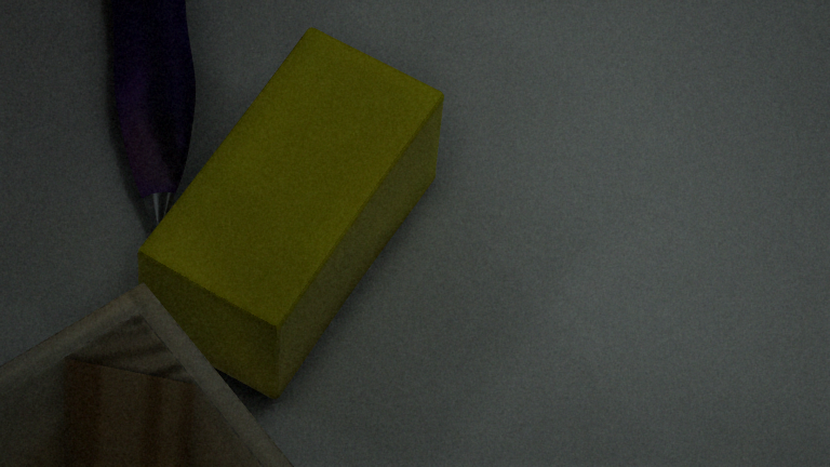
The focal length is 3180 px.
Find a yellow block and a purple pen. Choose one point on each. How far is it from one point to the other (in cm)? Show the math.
Yellow block: pixel (295, 238), depth ≈ 56.5 cm
Purple pen: pixel (149, 139), depth ≈ 59.9 cm
Offset across the image ≈ 3.4 cm
Depth offset = 59.9 - 56.5 = 3.4 cm
Straight-line distance = √(offset across the image² + depth offset²) = √(3.4² + 3.4²) = 4.8 cm
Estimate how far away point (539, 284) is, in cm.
59.8
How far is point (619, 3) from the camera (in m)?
0.634
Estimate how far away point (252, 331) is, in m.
0.560
